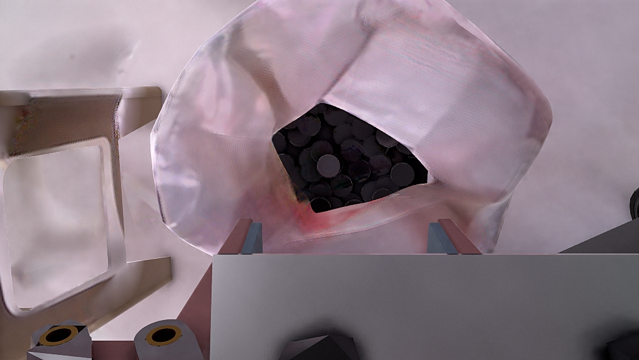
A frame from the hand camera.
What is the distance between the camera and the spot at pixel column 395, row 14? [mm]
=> It's roughly 374 mm from the lens.
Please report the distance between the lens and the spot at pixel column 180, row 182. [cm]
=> The depth is 41.7 cm.
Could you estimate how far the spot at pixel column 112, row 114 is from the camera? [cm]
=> 66.4 cm.
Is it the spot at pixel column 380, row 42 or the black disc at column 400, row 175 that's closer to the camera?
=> It's the spot at pixel column 380, row 42.
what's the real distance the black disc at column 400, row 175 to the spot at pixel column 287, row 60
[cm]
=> Around 32.4 cm.
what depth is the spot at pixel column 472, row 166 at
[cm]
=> I'd say 43.7 cm.
